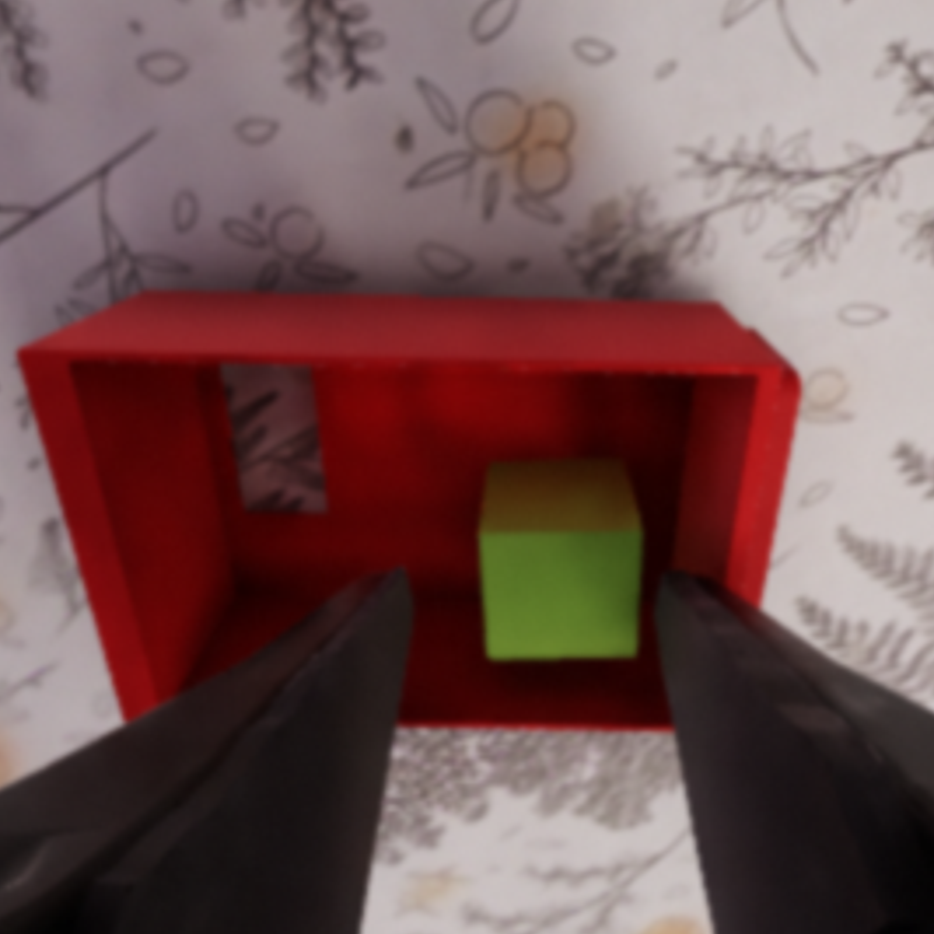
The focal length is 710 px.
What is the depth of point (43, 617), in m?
0.149
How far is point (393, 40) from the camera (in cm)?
10.5
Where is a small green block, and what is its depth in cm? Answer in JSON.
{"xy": [557, 550], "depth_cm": 10.9}
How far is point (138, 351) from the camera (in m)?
0.090
